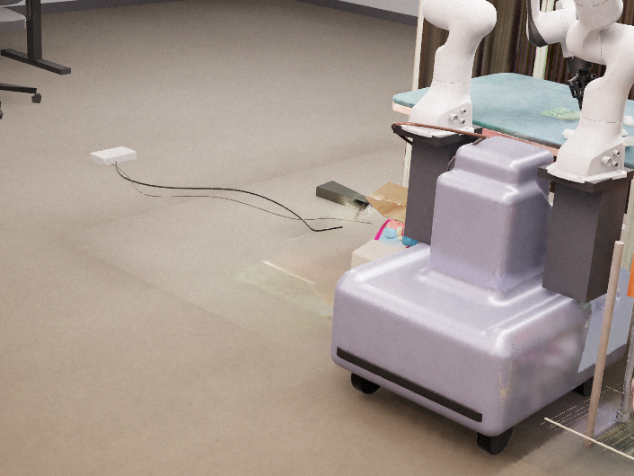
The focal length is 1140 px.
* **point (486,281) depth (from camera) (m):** 3.07
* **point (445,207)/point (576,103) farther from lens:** point (576,103)
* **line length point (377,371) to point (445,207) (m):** 0.49
